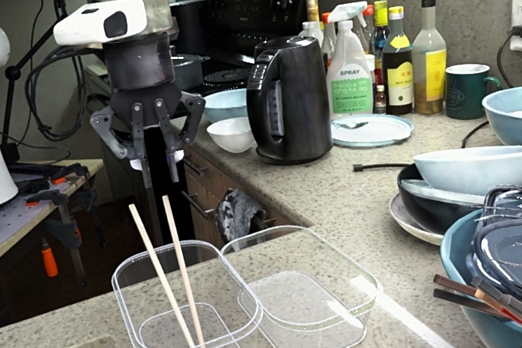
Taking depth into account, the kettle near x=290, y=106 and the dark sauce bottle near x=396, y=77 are 14.5 inches apart.
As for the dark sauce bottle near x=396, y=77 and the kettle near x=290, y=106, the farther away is the dark sauce bottle.
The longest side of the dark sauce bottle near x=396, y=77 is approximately 8.8 inches.
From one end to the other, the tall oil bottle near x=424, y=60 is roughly 9.6 inches.
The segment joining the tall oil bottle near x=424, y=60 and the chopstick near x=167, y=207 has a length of 31.0 inches.
